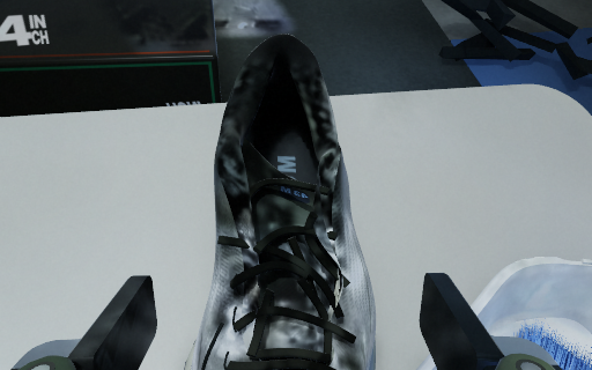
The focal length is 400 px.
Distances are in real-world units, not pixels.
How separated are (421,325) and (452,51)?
6.344 feet

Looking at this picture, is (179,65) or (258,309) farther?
(179,65)

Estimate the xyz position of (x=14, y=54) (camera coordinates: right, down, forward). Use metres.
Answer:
(-0.660, -0.305, 0.931)

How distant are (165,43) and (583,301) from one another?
1.006 meters

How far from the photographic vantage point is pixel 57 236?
27.6 cm

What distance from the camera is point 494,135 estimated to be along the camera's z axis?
38.2 cm

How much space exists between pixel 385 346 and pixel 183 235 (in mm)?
157

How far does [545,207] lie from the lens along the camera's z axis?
33.4 cm

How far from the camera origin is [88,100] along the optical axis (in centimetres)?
103.6

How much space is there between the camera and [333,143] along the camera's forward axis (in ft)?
0.783

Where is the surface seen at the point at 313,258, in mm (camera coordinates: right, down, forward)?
(9, 36, 196)

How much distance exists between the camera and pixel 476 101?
1.347 ft

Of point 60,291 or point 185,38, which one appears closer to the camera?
point 60,291

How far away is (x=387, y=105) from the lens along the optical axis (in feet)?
1.289

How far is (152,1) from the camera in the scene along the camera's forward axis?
111.1 centimetres

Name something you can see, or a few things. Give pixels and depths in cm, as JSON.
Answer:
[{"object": "grey shoe", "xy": [256, 264], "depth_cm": 18.2}]

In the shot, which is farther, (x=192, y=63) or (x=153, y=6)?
(x=153, y=6)

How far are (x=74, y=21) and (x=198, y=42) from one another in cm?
32.7
